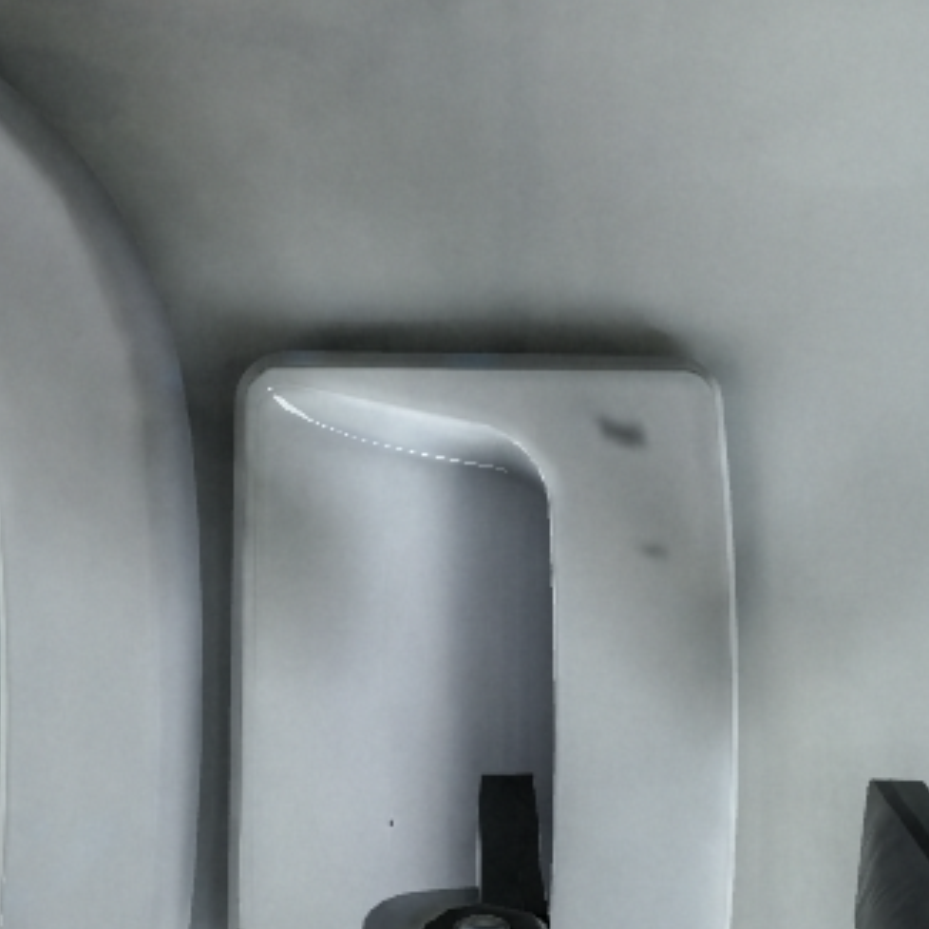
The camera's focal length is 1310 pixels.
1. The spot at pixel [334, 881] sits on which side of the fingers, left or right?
left
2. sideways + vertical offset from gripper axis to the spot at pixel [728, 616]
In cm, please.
0.7 centimeters to the right, then 2.5 centimeters up
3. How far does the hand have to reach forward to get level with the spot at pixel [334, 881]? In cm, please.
1.9 centimeters
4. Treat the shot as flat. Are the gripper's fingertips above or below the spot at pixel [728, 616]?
below
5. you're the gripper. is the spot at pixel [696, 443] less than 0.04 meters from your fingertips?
no
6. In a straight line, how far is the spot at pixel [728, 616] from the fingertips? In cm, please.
3.2 centimeters
